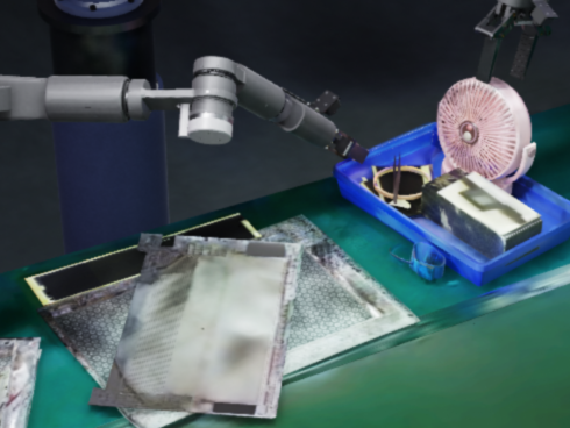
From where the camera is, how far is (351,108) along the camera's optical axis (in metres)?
3.925

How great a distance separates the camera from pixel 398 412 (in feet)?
6.130

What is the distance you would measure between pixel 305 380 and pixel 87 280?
1.152ft

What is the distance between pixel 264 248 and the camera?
213.1 centimetres

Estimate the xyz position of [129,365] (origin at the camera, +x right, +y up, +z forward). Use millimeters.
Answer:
(-194, -189, 1926)

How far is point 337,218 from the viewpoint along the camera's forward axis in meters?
2.209

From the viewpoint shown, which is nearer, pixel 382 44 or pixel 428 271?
pixel 428 271

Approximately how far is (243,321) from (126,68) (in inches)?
20.92

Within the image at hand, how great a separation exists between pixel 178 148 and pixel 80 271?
1687mm

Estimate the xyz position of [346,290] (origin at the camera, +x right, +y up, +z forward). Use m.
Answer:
(0.082, -0.102, 2.063)

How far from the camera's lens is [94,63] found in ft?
7.632

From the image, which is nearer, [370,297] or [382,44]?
[370,297]

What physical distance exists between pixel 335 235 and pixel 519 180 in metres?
0.283

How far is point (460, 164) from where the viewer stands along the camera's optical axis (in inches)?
88.10

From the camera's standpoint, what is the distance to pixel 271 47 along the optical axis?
164.87 inches

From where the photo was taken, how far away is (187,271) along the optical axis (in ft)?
6.853

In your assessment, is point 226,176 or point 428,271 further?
point 226,176

